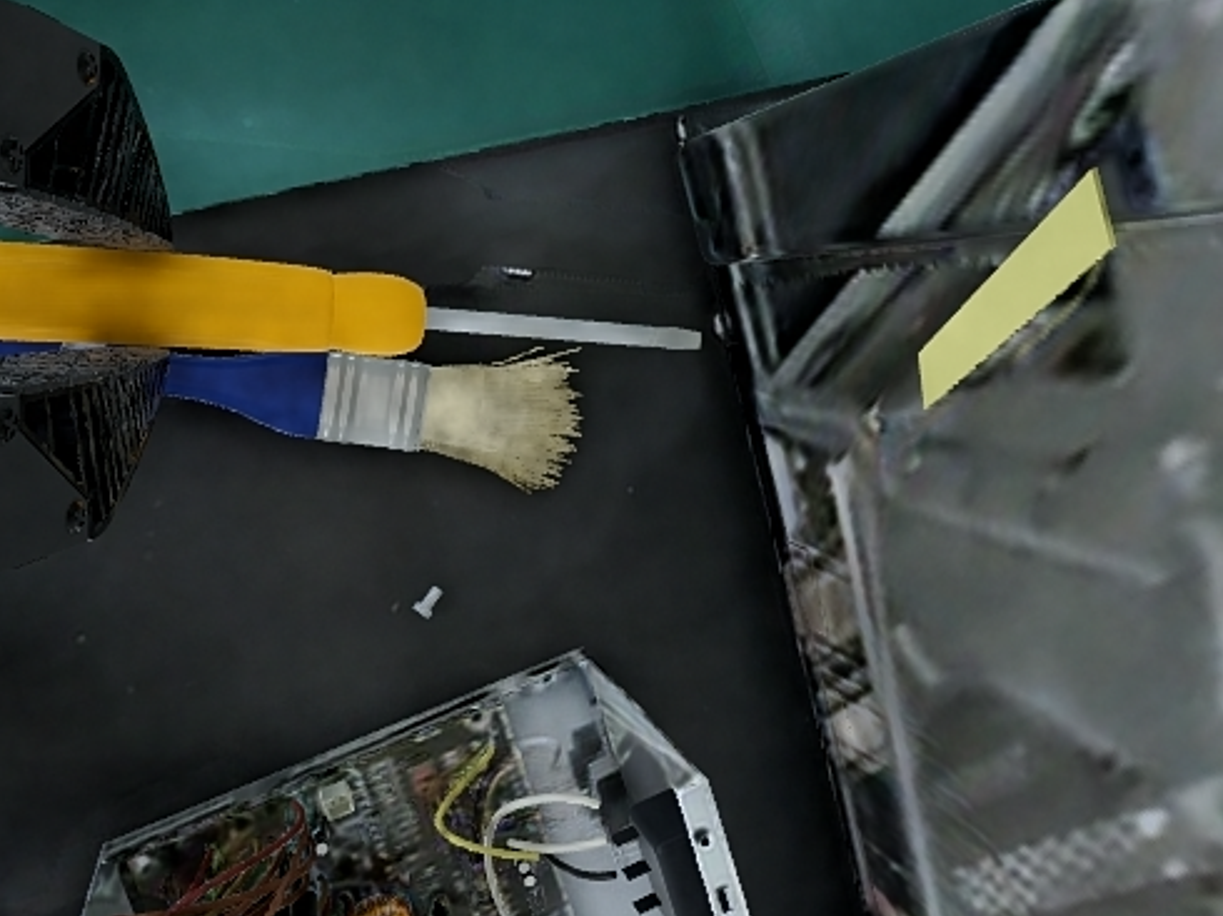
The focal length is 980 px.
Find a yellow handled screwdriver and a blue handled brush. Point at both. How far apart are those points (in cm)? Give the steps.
Yellow handled screwdriver: at (53, 288), depth ≈ 18.2 cm
Blue handled brush: at (517, 440), depth ≈ 26.9 cm
Offset across the image ≈ 9.4 cm
Depth offset = 26.9 - 18.2 = 8.7 cm
Straight-line distance = sqrt(offset across the image^2 + depth offset^2) = sqrt(9.4^2 + 8.7^2) = 12.8 cm
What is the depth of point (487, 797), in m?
0.28
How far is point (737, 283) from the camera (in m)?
0.28
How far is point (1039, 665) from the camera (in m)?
0.20
